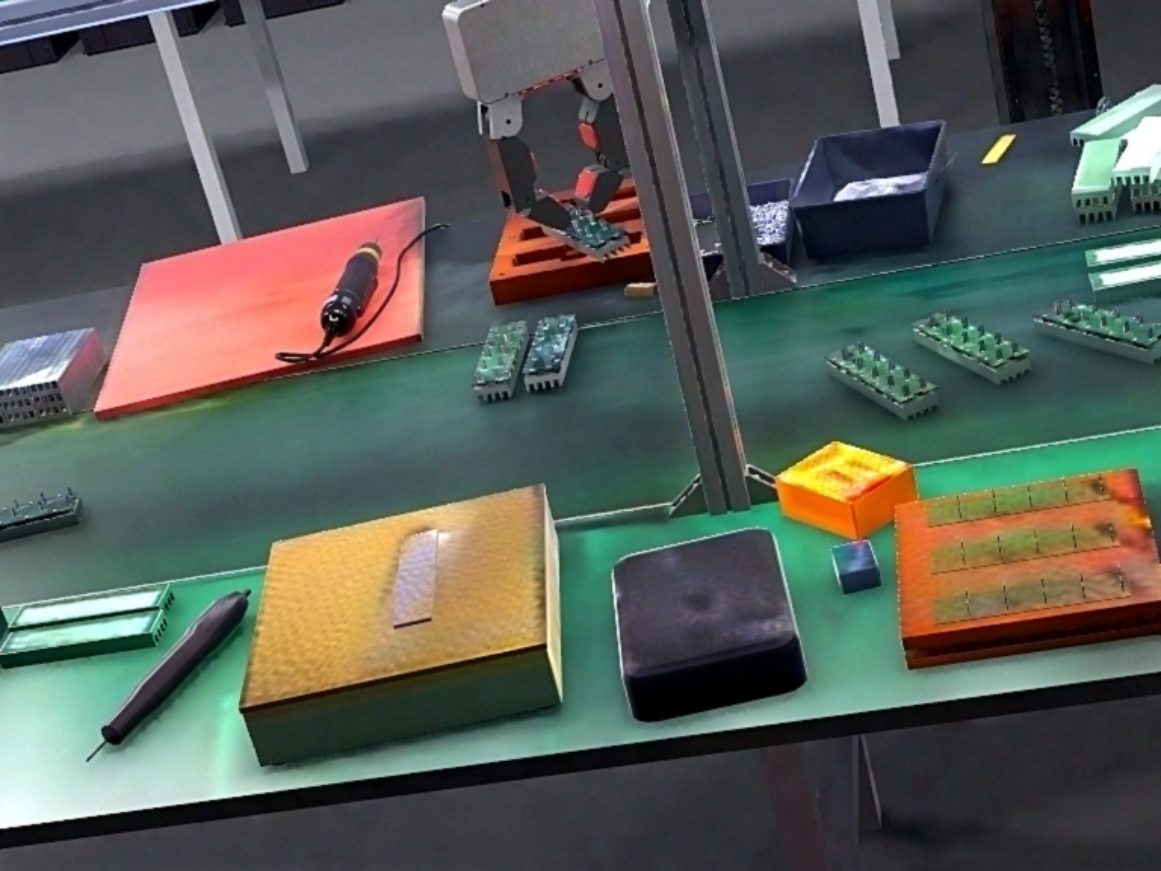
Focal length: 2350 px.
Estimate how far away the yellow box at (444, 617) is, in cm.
206.2
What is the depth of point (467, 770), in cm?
196.9
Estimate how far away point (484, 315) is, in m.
2.837
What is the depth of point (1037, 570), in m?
1.953
